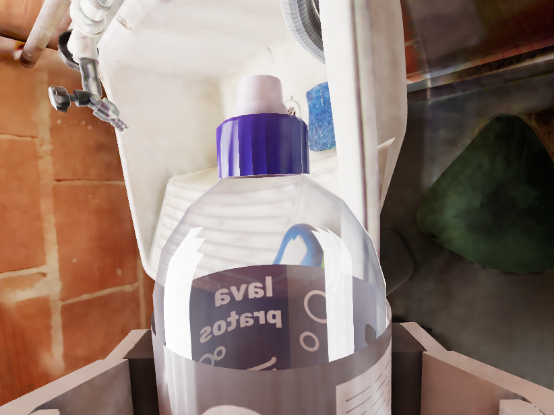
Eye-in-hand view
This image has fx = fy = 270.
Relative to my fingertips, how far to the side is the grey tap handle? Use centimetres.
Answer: left 23.6
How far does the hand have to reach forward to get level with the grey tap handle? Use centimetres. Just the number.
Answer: 23.5
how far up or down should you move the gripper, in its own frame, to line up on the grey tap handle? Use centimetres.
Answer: up 15.5
